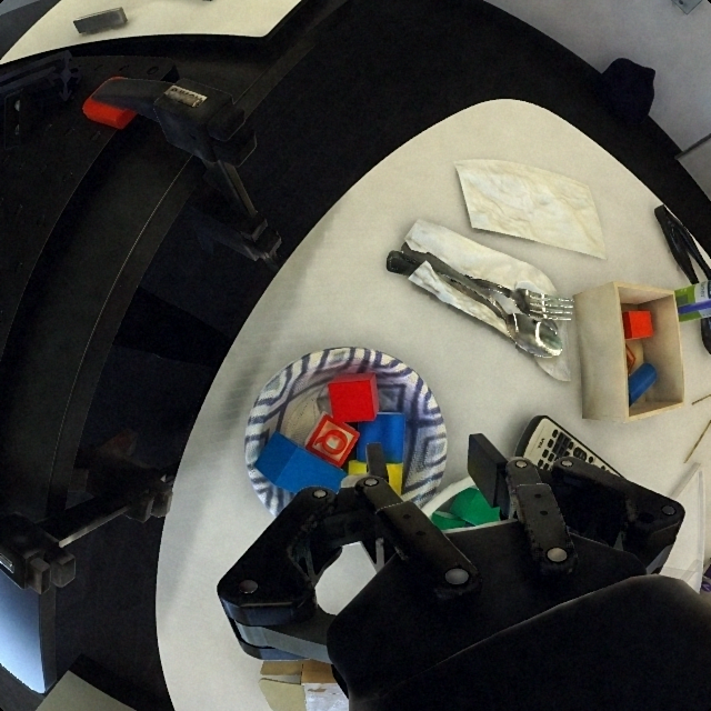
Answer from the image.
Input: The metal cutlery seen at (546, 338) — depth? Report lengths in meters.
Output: The depth is 0.295 m.
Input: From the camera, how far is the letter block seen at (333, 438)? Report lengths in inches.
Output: Roughly 9.7 in.
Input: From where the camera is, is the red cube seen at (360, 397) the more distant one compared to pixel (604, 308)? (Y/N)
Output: N
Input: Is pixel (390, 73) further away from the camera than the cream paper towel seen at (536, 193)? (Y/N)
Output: Y
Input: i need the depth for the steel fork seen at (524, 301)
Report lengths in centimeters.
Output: 30.5 cm.
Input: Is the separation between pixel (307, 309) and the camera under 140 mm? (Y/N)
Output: N
